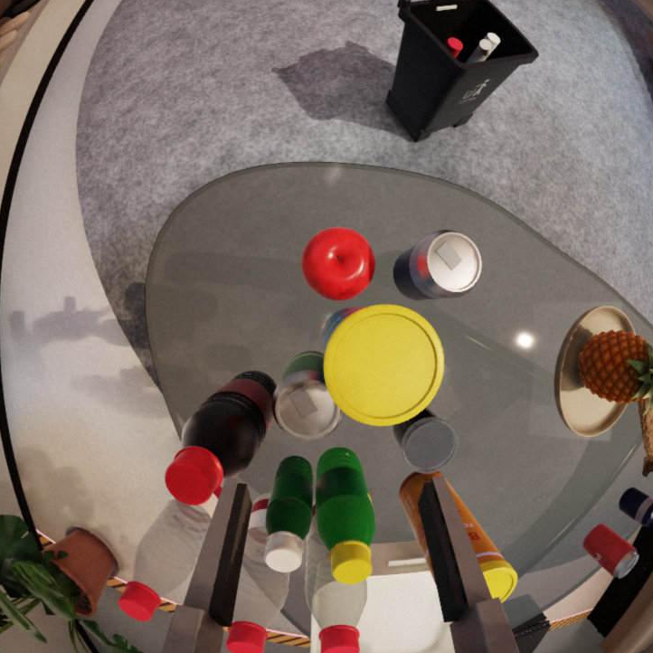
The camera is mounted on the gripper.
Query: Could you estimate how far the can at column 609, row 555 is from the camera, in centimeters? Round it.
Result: About 32 cm.
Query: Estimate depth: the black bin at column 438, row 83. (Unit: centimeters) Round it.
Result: 48 cm or so.
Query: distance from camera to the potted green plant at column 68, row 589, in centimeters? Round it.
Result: The depth is 54 cm.
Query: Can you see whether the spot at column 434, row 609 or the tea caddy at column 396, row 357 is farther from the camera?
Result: the spot at column 434, row 609
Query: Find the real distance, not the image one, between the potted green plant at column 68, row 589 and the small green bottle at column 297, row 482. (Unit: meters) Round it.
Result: About 1.02 m apart.
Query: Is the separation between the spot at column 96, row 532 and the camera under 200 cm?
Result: Yes.
